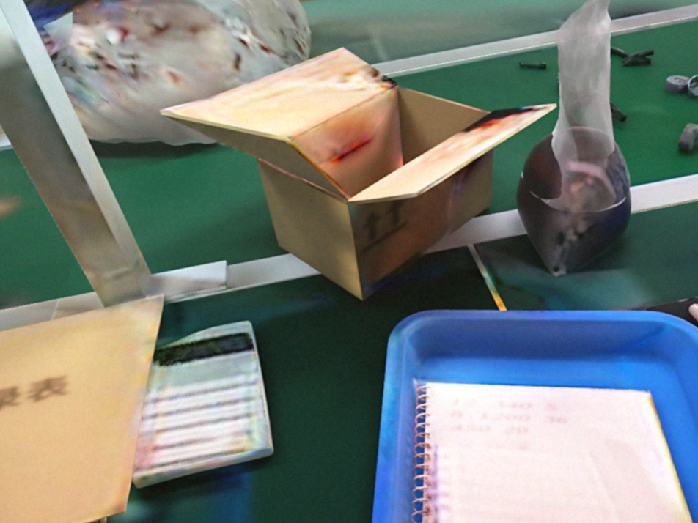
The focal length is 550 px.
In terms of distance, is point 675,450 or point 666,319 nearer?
point 675,450

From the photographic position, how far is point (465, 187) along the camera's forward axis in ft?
1.729

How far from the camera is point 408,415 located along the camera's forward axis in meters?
0.386

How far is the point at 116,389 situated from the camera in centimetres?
43.3

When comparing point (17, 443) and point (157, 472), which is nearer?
point (157, 472)

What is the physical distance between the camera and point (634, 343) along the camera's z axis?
0.412 meters

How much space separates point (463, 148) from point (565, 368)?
187 millimetres

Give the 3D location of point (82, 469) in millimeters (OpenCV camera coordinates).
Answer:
(-184, 144, 385)

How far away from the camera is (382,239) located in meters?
0.470

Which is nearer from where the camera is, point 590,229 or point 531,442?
point 531,442

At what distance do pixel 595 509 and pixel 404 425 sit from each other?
12.3 cm

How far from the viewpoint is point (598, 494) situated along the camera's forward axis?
13.12 inches

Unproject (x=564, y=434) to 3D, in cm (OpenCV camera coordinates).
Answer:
(14.1, 11.3, 36.4)

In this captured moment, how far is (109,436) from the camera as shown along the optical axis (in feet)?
1.317

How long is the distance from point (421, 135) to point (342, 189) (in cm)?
21.0

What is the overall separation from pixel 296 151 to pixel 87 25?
0.485 meters

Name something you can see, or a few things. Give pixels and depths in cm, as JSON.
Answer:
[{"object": "cardboard box", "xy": [393, 152], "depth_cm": 62.4}, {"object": "white lined notebook", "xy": [596, 459], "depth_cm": 34.9}]

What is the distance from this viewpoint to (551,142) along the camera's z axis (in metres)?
0.480
